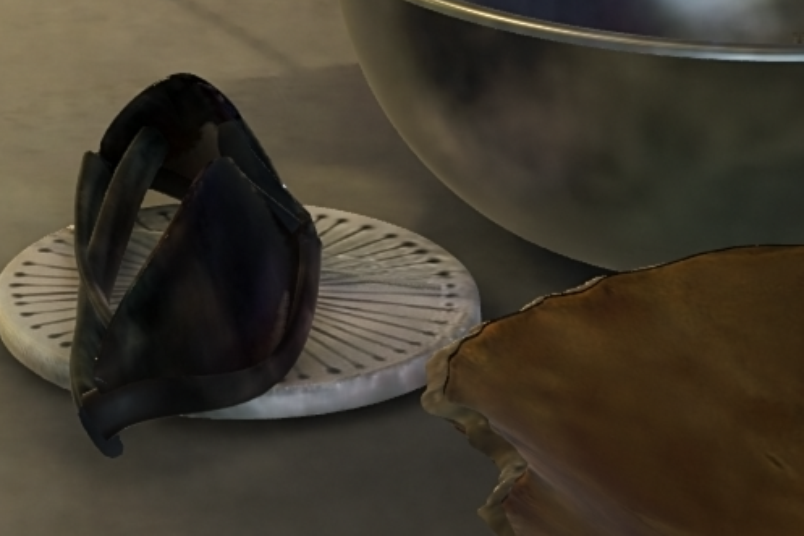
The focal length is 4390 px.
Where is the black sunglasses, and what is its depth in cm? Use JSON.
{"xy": [169, 350], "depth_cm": 87.6}
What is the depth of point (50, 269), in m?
0.95
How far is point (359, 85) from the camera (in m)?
1.09
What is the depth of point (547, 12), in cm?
106.2
